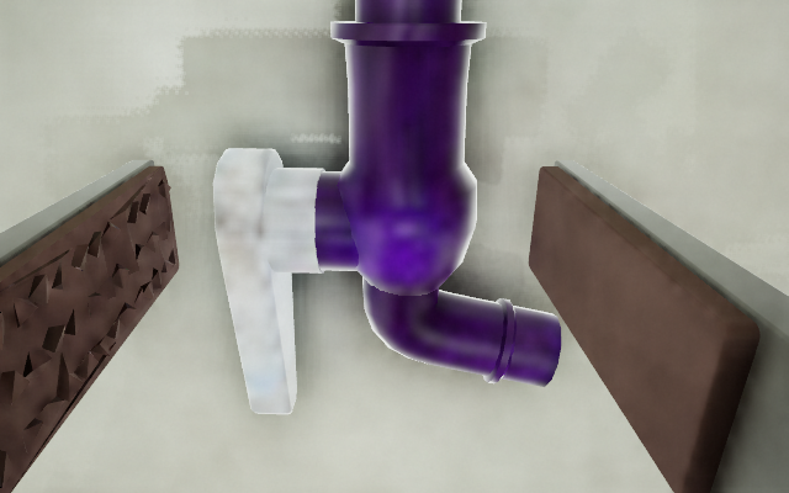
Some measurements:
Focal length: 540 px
### Where does pixel column 297, row 203 sit laterally compared with the fingertips? Report lengths in cm. Roughly is fine.
1 to the left

### Which one, up or down in the camera frame, makes the tool point straight at pixel column 335, row 261?
down

### What is the fingertip distance to pixel column 318, row 197? Report lengths in cm. Roughly is fine.
1

### What's the distance from my viewpoint to pixel column 335, row 261? Report lengths in cm. Roughly is fine.
11

